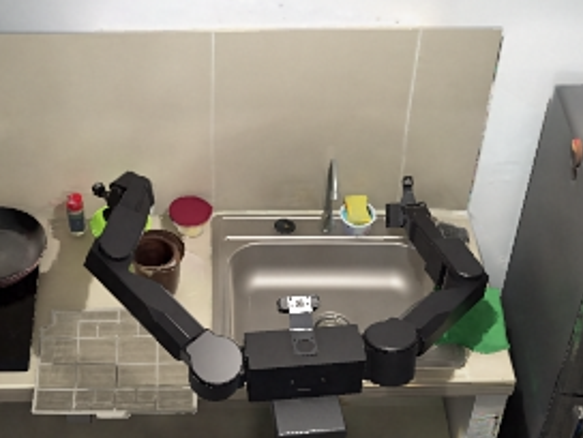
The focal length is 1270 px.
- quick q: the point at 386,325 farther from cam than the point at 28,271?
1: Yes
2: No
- 2
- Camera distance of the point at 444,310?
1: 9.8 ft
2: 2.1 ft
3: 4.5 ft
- 1
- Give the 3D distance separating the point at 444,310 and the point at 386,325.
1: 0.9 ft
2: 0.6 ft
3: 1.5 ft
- 2
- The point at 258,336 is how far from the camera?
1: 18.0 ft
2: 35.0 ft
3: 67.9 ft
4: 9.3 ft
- 4
